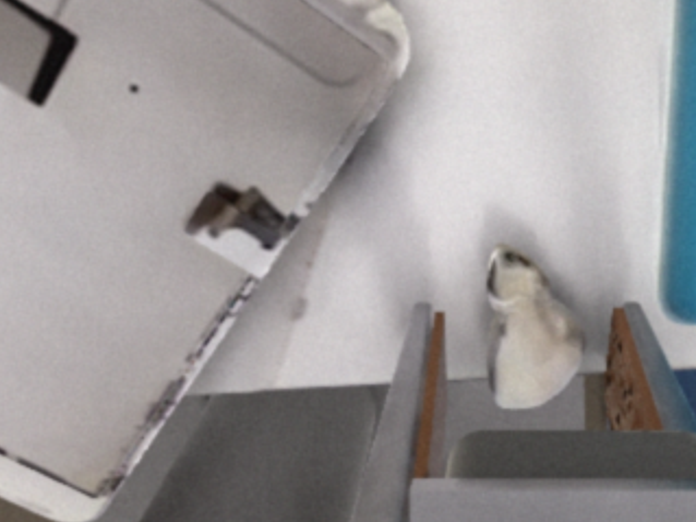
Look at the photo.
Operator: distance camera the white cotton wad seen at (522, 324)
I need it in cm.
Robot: 14.6 centimeters or so.
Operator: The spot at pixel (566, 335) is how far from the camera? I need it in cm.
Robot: 14.5 centimeters, roughly.
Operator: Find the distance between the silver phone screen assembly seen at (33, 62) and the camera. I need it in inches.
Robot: About 5.5 inches from the camera.
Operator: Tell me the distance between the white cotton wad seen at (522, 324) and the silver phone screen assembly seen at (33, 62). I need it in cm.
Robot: Close to 10.6 centimeters.
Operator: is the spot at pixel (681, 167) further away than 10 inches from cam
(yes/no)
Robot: no
